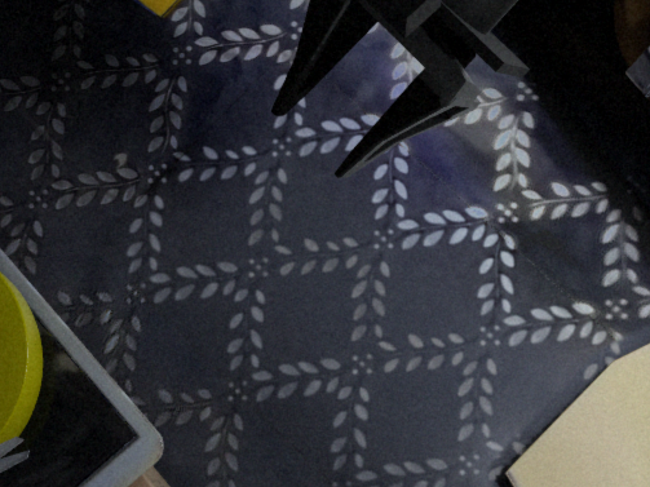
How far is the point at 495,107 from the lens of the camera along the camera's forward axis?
0.897m

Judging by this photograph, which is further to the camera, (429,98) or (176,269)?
(176,269)

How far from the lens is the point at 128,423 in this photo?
82.9 centimetres

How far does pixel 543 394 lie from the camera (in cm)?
86.1

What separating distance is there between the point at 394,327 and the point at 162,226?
0.498ft

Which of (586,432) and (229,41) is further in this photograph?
(229,41)

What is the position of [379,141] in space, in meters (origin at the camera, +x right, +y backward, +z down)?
(0.027, -0.735, -0.050)

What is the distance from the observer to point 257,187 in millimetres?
897

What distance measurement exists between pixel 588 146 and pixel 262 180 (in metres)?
0.194

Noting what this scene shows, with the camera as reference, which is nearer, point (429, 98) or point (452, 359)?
point (429, 98)

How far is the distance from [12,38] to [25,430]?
25.0cm

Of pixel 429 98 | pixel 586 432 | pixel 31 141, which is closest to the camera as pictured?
pixel 429 98

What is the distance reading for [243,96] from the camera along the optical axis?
90.8cm

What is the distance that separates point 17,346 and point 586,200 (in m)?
0.338

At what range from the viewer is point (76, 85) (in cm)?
91.3

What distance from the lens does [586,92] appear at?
895mm

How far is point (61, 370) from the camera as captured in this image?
2.736 feet

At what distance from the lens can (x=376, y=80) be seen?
90.5cm

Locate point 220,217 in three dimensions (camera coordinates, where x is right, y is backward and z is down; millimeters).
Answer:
(-63, -895, -15)

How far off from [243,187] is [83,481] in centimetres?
20.0

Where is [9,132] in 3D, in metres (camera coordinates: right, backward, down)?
(-0.192, -0.909, -0.068)

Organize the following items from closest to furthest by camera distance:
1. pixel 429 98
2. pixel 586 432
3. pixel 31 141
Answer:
pixel 429 98 < pixel 586 432 < pixel 31 141

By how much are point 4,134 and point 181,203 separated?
11.7cm
